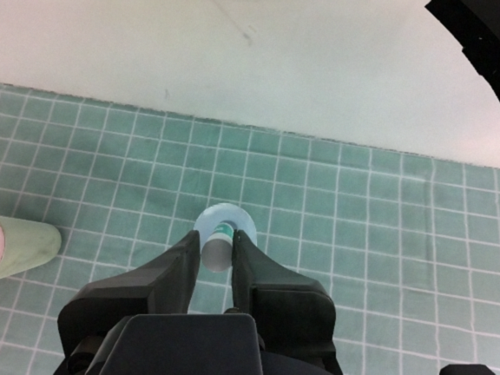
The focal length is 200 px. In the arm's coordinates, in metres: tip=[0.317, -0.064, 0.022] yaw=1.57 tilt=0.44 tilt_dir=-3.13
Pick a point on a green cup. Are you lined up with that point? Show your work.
Green cup: pixel (22, 246)
Going straight down, the gripper lands at: (218, 242)
Offset right in the image ≈ -0.228 m
Offset up in the image ≈ -0.013 m
Image right, in the arm's axes = (cos(yaw), sin(yaw)) = (cos(1.57), sin(1.57)) = (0.001, 1.000)
Image up, in the arm's axes = (-sin(yaw), cos(yaw)) = (-1.000, 0.001)
Move = offset right × image right + offset up × image up = -0.228 × (0.001, 1.000) + (-0.013) × (-1.000, 0.001) = (0.013, -0.228) m
Goal = tip + move = (0.317, -0.064) + (0.013, -0.228) = (0.330, -0.292) m
Length of the move = √(0.013² + (-0.228)²) = 0.228 m
Lined up (within 0.02 m)? 0.228 ≥ 0.02, so no
